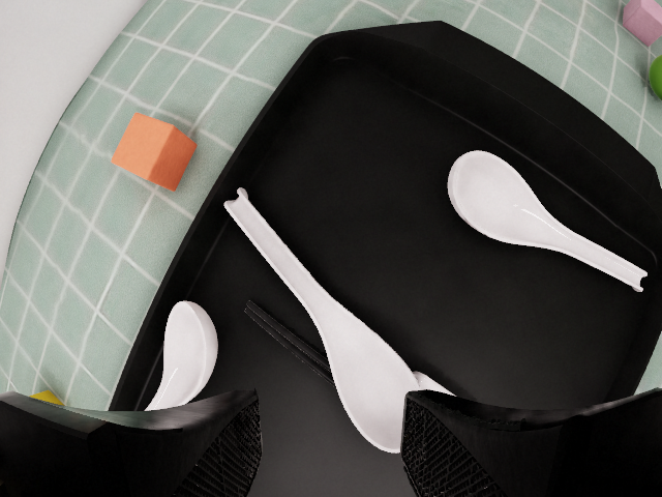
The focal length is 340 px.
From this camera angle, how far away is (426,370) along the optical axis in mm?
171

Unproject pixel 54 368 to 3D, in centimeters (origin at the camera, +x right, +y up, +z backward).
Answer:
(-21.7, -9.4, -19.4)

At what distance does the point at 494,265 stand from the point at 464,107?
91 millimetres

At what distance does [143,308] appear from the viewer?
190 millimetres

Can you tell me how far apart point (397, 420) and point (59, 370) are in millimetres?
246

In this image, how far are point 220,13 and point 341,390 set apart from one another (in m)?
0.27

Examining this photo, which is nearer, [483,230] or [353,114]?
[483,230]

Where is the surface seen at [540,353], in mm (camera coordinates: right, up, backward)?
(121, -61, -165)

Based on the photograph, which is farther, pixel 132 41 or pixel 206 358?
pixel 132 41

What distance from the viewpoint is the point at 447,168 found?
179mm

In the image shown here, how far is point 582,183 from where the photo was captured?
0.16 metres

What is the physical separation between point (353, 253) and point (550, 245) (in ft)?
0.37

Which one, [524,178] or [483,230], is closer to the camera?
[483,230]

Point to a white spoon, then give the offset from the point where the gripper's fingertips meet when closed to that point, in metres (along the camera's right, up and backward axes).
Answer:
(353, 344), offset (0.011, 0.003, -0.083)

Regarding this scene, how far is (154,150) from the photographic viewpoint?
0.16 m

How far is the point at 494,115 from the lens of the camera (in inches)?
6.58

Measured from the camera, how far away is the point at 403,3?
19.2 centimetres

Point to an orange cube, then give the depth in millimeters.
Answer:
(155, 141), 162 millimeters

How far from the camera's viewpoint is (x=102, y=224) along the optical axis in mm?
197
